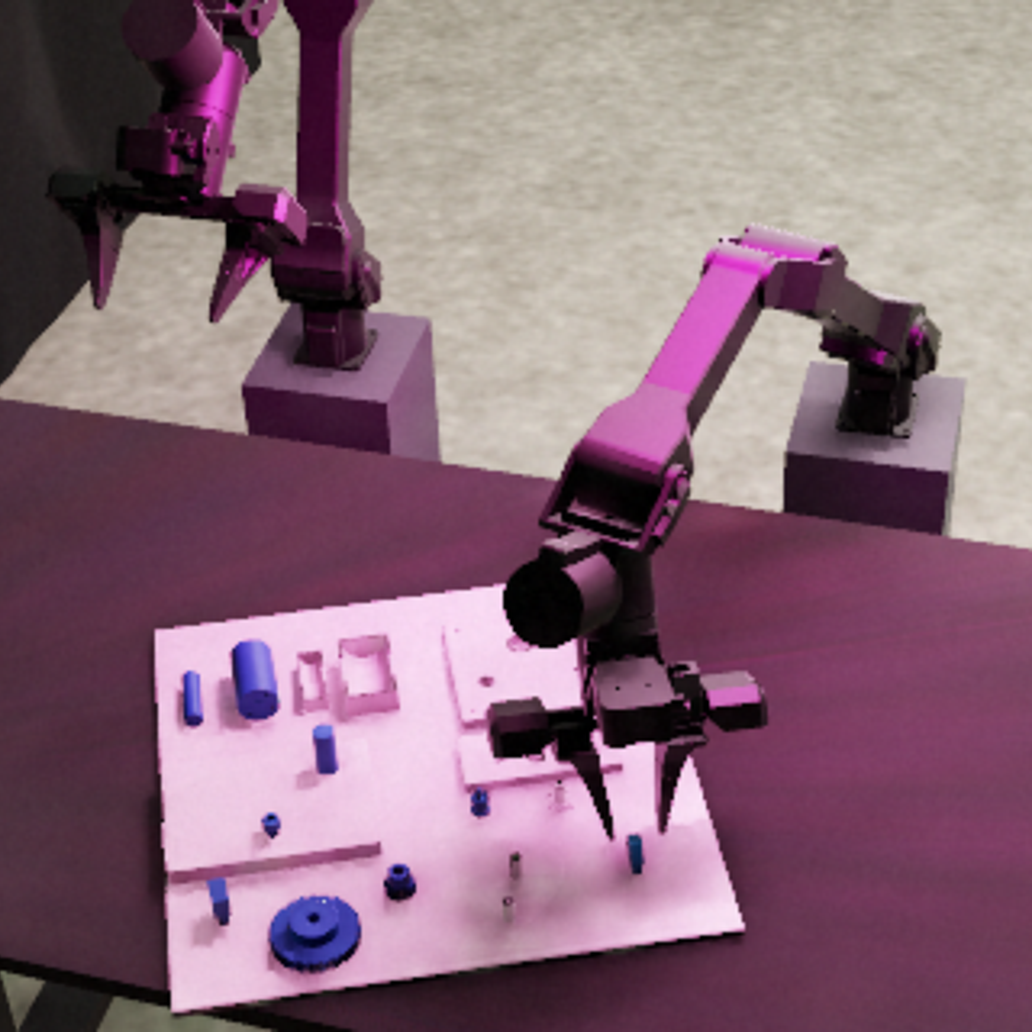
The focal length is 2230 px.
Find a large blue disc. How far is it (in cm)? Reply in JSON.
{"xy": [298, 936], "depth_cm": 148.3}
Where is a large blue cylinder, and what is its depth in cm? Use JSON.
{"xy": [256, 707], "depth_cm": 166.5}
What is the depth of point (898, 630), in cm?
173.0
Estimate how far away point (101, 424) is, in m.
2.00
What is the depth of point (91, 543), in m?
1.86
